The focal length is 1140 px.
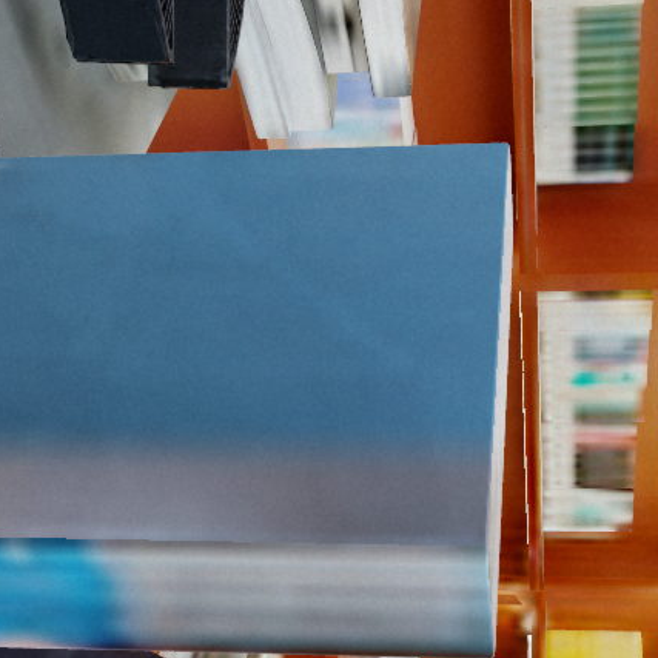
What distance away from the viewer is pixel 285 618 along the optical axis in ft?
0.615

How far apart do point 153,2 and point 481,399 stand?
0.149m

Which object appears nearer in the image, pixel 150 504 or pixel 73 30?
pixel 150 504

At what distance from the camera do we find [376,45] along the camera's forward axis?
1.862ft

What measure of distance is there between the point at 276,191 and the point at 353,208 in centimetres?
2.3

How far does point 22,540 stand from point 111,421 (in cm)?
3.0

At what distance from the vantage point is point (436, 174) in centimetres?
27.8

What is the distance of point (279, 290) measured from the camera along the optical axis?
241mm

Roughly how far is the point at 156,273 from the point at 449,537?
0.106m

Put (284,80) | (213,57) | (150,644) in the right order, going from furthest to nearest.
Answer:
(284,80), (213,57), (150,644)

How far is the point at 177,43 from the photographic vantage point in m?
0.364

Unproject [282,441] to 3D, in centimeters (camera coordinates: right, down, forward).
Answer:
(-0.8, 2.0, 19.8)

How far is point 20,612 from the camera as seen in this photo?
19.6cm

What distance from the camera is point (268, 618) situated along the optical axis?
188 mm

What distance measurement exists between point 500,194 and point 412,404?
81mm

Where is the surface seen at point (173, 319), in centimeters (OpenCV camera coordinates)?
(-3.2, -0.2, 23.6)

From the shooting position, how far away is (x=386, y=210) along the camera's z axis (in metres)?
0.265

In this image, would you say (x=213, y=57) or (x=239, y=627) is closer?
(x=239, y=627)

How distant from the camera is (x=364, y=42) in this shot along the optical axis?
0.568 meters

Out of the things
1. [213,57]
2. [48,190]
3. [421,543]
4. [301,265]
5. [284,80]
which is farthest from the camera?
[284,80]

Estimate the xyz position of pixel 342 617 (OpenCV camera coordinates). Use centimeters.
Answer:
(0.2, 4.7, 18.5)

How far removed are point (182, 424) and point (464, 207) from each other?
0.092 meters

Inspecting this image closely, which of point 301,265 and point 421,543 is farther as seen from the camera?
point 301,265
